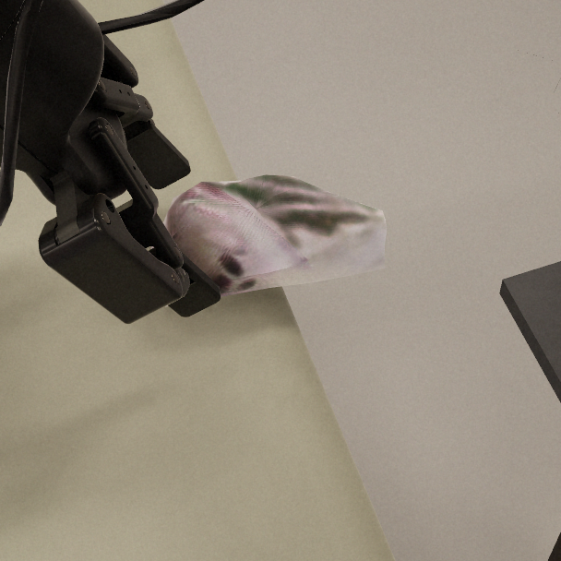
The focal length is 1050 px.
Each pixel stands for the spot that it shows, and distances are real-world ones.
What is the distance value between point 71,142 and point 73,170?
0.41 inches

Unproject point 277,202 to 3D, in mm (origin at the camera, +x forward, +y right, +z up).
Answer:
(502, -2, 37)

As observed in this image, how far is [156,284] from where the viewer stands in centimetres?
41.0

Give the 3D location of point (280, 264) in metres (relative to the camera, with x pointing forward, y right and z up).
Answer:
(0.496, 0.000, 0.008)

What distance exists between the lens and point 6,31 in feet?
1.17

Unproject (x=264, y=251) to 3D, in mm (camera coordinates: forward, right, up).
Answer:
(497, -8, 14)

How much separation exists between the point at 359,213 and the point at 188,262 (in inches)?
4.08

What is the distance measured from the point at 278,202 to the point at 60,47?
0.509ft

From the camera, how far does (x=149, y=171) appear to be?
516 mm

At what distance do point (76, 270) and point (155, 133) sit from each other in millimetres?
124

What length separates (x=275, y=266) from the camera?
496 mm

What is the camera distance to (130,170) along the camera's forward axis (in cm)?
42.2

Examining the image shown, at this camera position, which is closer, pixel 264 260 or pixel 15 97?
pixel 15 97

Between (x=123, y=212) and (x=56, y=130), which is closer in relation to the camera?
(x=56, y=130)

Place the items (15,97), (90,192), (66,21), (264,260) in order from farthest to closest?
(264,260)
(90,192)
(66,21)
(15,97)

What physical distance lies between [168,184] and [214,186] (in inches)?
1.33

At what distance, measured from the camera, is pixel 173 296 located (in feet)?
1.37

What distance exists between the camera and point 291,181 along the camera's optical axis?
0.51 metres

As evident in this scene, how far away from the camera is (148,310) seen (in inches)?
16.62

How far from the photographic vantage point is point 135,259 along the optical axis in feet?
1.30

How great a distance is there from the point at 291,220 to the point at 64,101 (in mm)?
150

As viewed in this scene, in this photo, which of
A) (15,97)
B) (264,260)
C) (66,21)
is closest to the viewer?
(15,97)
